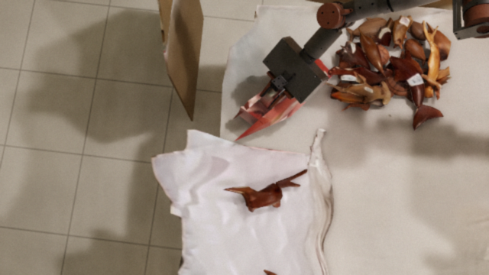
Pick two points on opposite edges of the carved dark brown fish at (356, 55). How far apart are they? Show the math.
Real span ≈ 5.1 cm
Opposite edges: (351, 64), (361, 48)
Span in the image = sqrt((361 - 351)^2 + (64 - 48)^2) = 19 px
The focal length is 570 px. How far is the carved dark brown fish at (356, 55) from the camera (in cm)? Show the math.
Depth = focal length * real span / span in the image = 570 * 5.1 / 19 = 153.0 cm
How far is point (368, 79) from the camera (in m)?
1.535
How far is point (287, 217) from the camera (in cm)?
148.5
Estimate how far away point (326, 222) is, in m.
1.481
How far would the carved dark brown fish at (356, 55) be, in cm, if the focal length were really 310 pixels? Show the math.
Depth = focal length * real span / span in the image = 310 * 5.1 / 19 = 83.2 cm
